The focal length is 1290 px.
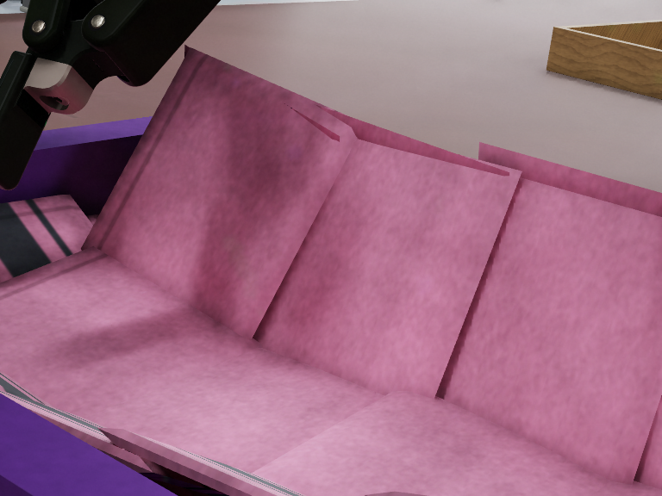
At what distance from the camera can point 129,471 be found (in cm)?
26.5

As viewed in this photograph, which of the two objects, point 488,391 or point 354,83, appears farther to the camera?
point 354,83

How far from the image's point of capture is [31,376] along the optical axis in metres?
0.400

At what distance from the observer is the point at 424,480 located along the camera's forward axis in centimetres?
37.2

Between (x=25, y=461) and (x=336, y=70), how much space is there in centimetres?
79.7

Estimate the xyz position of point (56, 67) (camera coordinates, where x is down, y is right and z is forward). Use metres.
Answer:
(-0.054, -0.082, 0.385)

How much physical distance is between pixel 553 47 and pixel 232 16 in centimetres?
30.9

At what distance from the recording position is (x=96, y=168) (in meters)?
0.512

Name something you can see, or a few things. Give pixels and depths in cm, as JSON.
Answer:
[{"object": "box", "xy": [609, 58], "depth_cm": 110.2}]

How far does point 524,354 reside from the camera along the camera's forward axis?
16.32 inches

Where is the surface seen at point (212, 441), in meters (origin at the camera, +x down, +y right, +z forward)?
(0.058, -0.035, 0.384)

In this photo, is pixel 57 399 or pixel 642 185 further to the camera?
pixel 642 185

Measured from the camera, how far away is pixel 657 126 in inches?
38.28

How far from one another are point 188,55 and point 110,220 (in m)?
0.069

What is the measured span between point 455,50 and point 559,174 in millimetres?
790

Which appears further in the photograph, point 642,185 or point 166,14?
point 642,185

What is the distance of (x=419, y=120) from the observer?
35.29 inches

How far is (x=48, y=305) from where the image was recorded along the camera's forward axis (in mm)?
437
